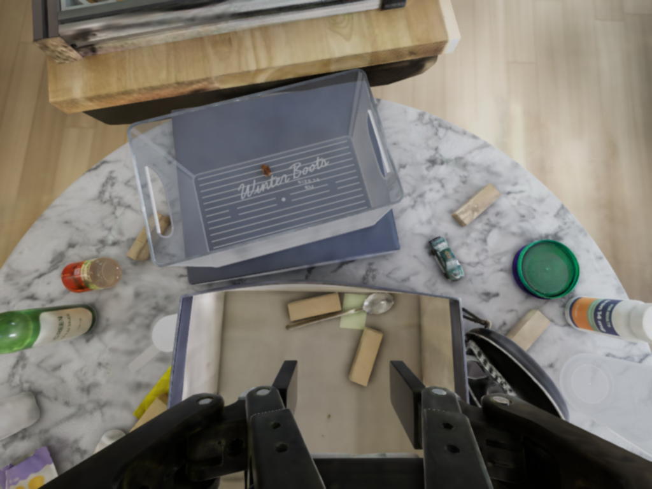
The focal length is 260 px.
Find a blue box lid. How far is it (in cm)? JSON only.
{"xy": [361, 244], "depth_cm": 37.4}
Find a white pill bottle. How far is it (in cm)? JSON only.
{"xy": [583, 311], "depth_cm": 36.1}
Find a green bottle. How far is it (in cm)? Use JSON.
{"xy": [37, 323], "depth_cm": 31.0}
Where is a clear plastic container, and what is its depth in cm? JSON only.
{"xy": [319, 135], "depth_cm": 37.1}
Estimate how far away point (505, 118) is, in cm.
123.2
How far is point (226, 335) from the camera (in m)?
0.38
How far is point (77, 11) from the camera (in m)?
0.35
